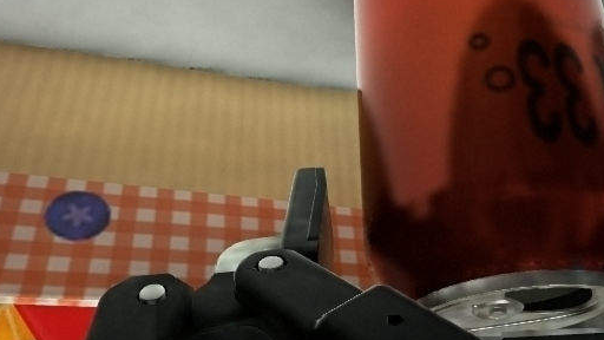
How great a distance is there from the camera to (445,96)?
14.4 cm

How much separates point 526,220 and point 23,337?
26.0cm

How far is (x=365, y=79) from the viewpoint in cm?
17.0

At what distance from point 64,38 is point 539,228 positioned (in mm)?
189

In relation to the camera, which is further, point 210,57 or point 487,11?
point 210,57

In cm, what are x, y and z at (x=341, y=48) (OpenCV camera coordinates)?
(1.5, -4.4, 26.0)

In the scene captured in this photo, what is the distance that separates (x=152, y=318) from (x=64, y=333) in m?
0.176

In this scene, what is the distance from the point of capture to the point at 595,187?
0.130 m

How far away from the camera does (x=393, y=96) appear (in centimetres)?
15.5

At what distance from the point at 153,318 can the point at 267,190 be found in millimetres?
129

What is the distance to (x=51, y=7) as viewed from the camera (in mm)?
243

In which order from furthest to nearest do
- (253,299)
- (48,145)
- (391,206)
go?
(48,145), (391,206), (253,299)

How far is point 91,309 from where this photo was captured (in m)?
0.270

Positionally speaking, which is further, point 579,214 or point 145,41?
point 145,41

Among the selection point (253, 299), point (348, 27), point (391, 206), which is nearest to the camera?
point (253, 299)

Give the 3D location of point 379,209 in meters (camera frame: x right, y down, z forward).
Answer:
(0.016, 0.008, 0.149)

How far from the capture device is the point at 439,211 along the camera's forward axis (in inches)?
5.32

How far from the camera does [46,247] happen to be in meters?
0.204

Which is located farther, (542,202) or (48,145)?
(48,145)

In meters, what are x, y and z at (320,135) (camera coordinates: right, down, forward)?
(0.007, -0.013, 0.260)

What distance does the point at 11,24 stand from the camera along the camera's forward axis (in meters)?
0.250

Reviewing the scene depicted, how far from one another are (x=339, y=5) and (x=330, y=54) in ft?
0.087

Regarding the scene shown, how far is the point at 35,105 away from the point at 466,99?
0.508 feet
